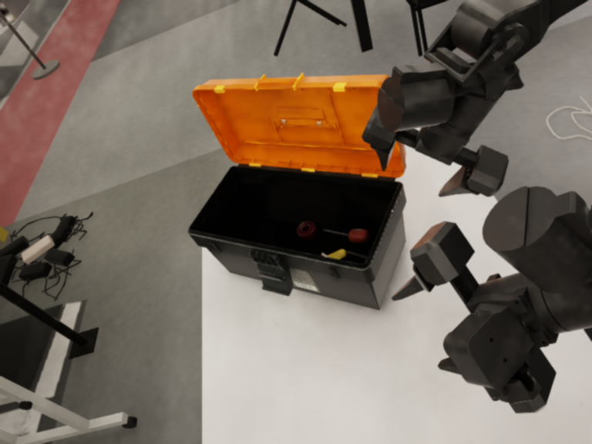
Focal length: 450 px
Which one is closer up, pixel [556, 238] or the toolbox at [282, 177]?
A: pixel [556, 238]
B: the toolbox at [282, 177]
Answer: A: pixel [556, 238]
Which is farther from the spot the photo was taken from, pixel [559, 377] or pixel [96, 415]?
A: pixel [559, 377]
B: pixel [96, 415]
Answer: B: pixel [96, 415]
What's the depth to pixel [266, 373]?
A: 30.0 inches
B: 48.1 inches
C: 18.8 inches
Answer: A: 30.0 inches
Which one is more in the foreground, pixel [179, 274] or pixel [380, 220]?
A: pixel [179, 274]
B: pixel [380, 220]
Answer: B: pixel [380, 220]
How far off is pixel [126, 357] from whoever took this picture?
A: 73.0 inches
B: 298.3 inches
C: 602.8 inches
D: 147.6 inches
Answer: A: 73.0 inches
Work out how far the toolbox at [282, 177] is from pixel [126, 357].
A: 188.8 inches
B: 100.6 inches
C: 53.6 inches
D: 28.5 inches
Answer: C: 53.6 inches
